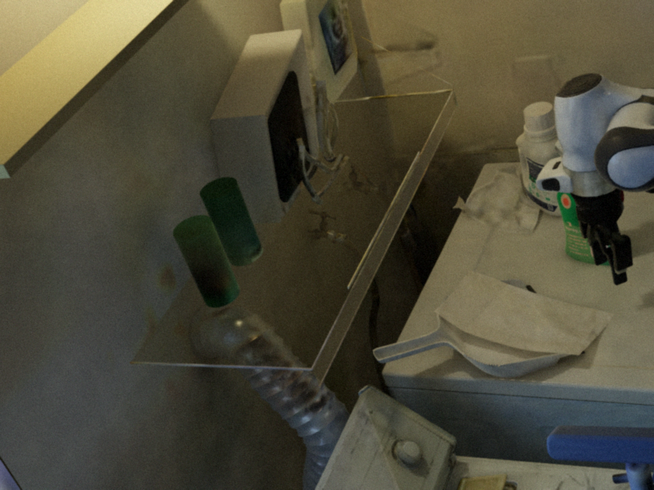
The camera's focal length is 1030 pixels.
the crumpled white sheet at (502, 191) depth value (centimetres) = 215
measured depth of the dryer knob at (410, 459) (centimetres) = 161
Euclidean the dryer knob at (410, 459)–the crumpled white sheet at (502, 191) (centimetres) = 74
Euclidean distance the point at (379, 282) to the point at (476, 381) (centimetres) = 77
more distant of the point at (476, 381) / the point at (471, 239) = point at (471, 239)
camera-to-point at (379, 282) distance (centimetres) = 250
camera range to the point at (24, 305) (centimetres) = 140
